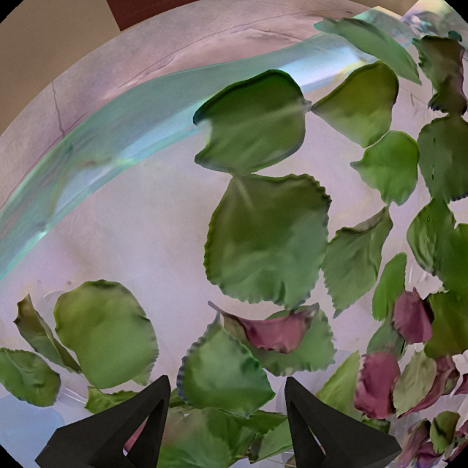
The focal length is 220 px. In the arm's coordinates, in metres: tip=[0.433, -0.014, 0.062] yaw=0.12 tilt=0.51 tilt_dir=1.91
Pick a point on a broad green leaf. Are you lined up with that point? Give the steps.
Broad green leaf: pixel (238, 385)
Going straight down, the gripper lands at: (228, 383)
Error right in the image ≈ 0.006 m
Error up in the image ≈ -0.003 m
Image right, in the arm's axes = (cos(yaw), sin(yaw)) = (cos(0.12), sin(0.12)) = (0.993, 0.120)
Image up, in the arm's axes = (-sin(yaw), cos(yaw)) = (-0.120, 0.993)
Move = error right × image right + error up × image up = 0.006 × (0.993, 0.120) + (-0.003) × (-0.120, 0.993) = (0.006, -0.002) m
Goal = tip + move = (0.433, -0.014) + (0.006, -0.002) = (0.439, -0.016) m
Distance to move = √(0.006² + (-0.002)²) = 0.006 m
Lined up (within 0.02 m)? 0.006 < 0.02, so yes
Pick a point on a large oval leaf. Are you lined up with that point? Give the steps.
Large oval leaf: pixel (286, 254)
Going straight down, the gripper lands at: (228, 383)
Error right in the image ≈ 0.033 m
Error up in the image ≈ 0.075 m
Image right, in the arm's axes = (cos(yaw), sin(yaw)) = (cos(0.12), sin(0.12)) = (0.993, 0.120)
Image up, in the arm's axes = (-sin(yaw), cos(yaw)) = (-0.120, 0.993)
Move = error right × image right + error up × image up = 0.033 × (0.993, 0.120) + 0.075 × (-0.120, 0.993) = (0.024, 0.078) m
Goal = tip + move = (0.433, -0.014) + (0.024, 0.078) = (0.457, 0.064) m
Distance to move = √(0.024² + 0.078²) = 0.082 m
Lined up (within 0.02 m)? 0.082 ≥ 0.02, so no
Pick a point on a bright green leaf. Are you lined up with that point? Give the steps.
Bright green leaf: pixel (399, 175)
Going straight down, the gripper lands at: (228, 383)
Error right in the image ≈ 0.128 m
Error up in the image ≈ 0.130 m
Image right, in the arm's axes = (cos(yaw), sin(yaw)) = (cos(0.12), sin(0.12)) = (0.993, 0.120)
Image up, in the arm's axes = (-sin(yaw), cos(yaw)) = (-0.120, 0.993)
Move = error right × image right + error up × image up = 0.128 × (0.993, 0.120) + 0.130 × (-0.120, 0.993) = (0.112, 0.144) m
Goal = tip + move = (0.433, -0.014) + (0.112, 0.144) = (0.545, 0.130) m
Distance to move = √(0.112² + 0.144²) = 0.182 m
Lined up (within 0.02 m)? 0.182 ≥ 0.02, so no
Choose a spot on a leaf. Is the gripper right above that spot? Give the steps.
Leaf: pixel (374, 40)
Going straight down, the gripper lands at: (228, 383)
Error right in the image ≈ 0.104 m
Error up in the image ≈ 0.190 m
Image right, in the arm's axes = (cos(yaw), sin(yaw)) = (cos(0.12), sin(0.12)) = (0.993, 0.120)
Image up, in the arm's axes = (-sin(yaw), cos(yaw)) = (-0.120, 0.993)
Move = error right × image right + error up × image up = 0.104 × (0.993, 0.120) + 0.190 × (-0.120, 0.993) = (0.080, 0.201) m
Goal = tip + move = (0.433, -0.014) + (0.080, 0.201) = (0.513, 0.187) m
Distance to move = √(0.080² + 0.201²) = 0.216 m
Lined up (within 0.02 m)? 0.216 ≥ 0.02, so no
